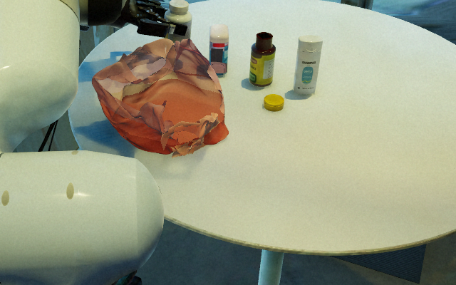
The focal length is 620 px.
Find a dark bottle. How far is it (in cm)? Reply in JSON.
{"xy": [261, 53], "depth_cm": 121.1}
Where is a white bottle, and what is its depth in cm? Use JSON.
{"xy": [306, 75], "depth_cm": 121.8}
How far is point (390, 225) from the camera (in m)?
0.954
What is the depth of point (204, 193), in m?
0.994
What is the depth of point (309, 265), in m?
2.275
